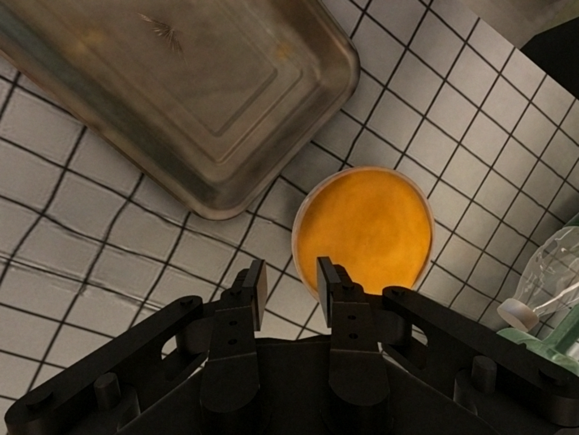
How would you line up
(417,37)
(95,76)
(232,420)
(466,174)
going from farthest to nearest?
(466,174) > (417,37) > (95,76) > (232,420)

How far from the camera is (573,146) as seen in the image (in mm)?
305

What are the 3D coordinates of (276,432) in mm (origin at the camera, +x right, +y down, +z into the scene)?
(-3, 43, 55)

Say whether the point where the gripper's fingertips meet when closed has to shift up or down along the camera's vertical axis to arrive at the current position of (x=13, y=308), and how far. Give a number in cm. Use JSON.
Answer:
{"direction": "down", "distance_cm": 3.7}

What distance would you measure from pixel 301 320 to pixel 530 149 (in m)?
0.30

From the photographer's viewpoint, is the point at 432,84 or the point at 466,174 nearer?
the point at 432,84

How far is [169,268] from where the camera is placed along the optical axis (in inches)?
9.26

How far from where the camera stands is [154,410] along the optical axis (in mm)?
62

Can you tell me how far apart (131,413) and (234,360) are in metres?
0.03

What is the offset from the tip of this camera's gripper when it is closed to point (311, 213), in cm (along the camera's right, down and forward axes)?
(1.4, -3.7, 4.6)

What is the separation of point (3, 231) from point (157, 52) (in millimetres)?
174

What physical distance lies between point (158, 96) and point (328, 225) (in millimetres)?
160

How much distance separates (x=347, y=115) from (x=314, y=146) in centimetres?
4.0

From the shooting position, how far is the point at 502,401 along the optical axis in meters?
0.07

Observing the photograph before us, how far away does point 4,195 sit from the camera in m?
0.20

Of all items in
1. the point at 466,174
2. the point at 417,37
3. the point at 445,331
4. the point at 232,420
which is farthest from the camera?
the point at 466,174

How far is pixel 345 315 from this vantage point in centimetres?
8.5

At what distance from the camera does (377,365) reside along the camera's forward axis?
0.198 ft

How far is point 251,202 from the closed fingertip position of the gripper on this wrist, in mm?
91

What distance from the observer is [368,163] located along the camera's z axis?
257 mm

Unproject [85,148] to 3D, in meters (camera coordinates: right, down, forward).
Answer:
(-0.152, -0.052, 0.206)

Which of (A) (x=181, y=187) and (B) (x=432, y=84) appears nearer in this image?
(A) (x=181, y=187)

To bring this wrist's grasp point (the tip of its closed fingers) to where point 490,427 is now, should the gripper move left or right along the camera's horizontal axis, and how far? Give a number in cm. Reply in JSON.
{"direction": "right", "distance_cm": 3.9}

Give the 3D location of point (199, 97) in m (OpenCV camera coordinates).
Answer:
(-0.070, -0.093, 0.215)

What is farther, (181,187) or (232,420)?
(181,187)

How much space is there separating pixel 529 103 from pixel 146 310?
1.379 ft

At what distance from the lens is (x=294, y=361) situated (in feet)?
0.24
